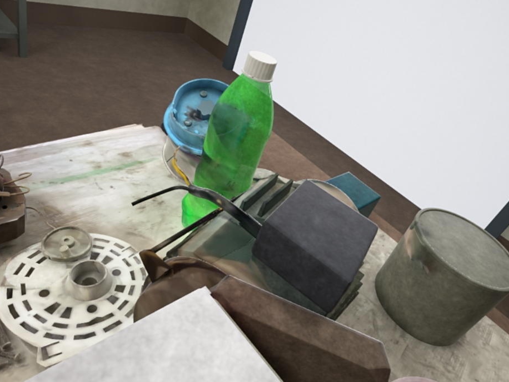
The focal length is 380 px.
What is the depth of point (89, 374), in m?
0.142
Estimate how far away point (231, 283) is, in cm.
24.0
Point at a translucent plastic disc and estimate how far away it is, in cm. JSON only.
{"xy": [58, 244], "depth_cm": 36.7}
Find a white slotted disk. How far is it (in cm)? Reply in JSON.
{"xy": [68, 287], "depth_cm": 33.0}
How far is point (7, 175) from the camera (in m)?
0.383
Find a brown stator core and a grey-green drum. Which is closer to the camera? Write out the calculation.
Brown stator core: pixel (5, 201), depth ≈ 35.7 cm
Grey-green drum: pixel (420, 273), depth ≈ 41.8 cm
Compare the depths: 35.7 < 41.8
Closer to the camera: brown stator core
